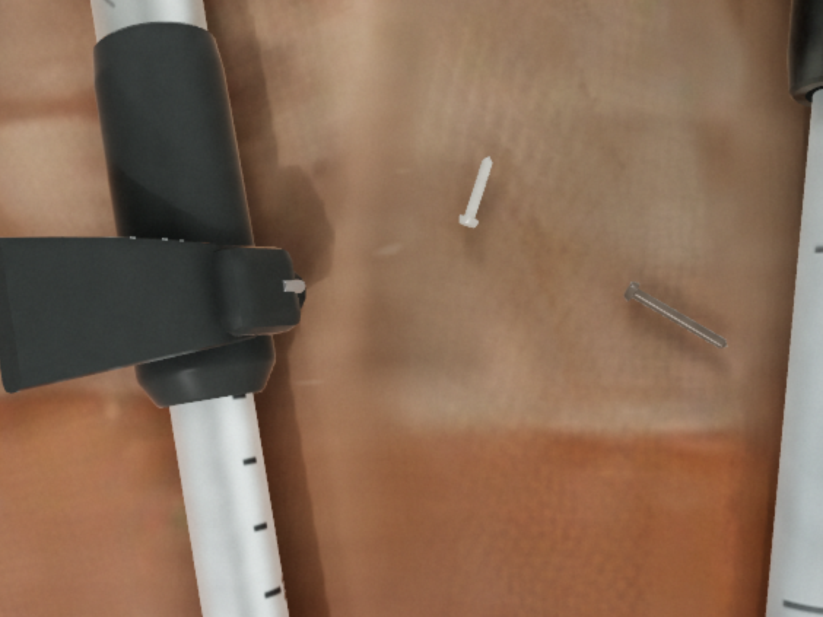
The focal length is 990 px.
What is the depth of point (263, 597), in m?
0.16
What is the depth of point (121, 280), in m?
0.14
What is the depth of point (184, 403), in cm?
15.8
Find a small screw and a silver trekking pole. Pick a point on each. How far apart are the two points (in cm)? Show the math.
Small screw: pixel (702, 331), depth ≈ 16.7 cm
Silver trekking pole: pixel (177, 213), depth ≈ 15.5 cm
Gap across the image ≈ 8.8 cm
Depth gap = 16.7 − 15.5 = 1.2 cm
Straight-line distance = √(gap across the image² + depth gap²) = √(8.8² + 1.2²) = 8.9 cm
